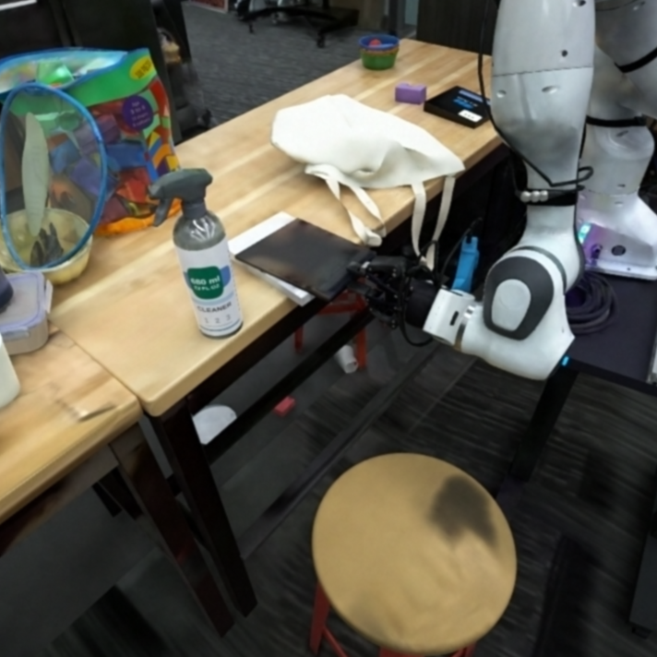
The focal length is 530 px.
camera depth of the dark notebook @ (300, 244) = 36.9 inches.
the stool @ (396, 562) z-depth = 34.5 inches.
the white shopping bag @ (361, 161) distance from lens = 42.3 inches.
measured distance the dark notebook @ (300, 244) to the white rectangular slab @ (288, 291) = 4.5 inches.
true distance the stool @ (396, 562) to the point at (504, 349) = 16.1 inches.
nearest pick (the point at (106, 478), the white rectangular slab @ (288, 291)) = The white rectangular slab @ (288, 291).
